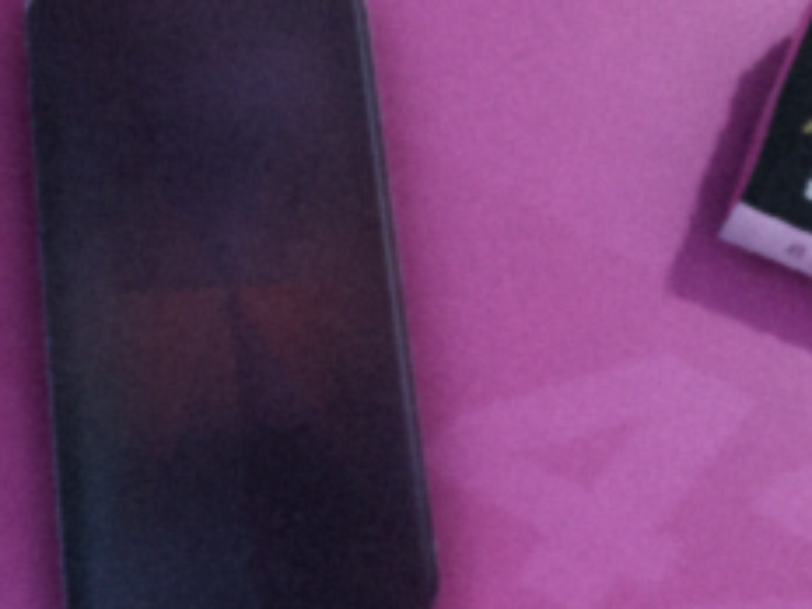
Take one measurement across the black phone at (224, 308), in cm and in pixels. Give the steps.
Real size ≈ 7.6 cm
Edges: (45, 322), (405, 294)
Size in the image = √((405 - 45)² + (322 - 294)²) = 361 px
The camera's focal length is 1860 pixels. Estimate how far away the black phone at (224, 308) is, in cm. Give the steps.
Depth = focal length × real size / size in the image = 1860 × 7.6 / 361 = 39.2 cm
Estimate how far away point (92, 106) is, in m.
0.403
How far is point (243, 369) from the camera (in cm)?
39.1
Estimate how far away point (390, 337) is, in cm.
39.8
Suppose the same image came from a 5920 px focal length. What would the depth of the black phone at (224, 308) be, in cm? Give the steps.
Depth = focal length × real size / size in the image = 5920 × 7.6 / 361 = 124.6 cm
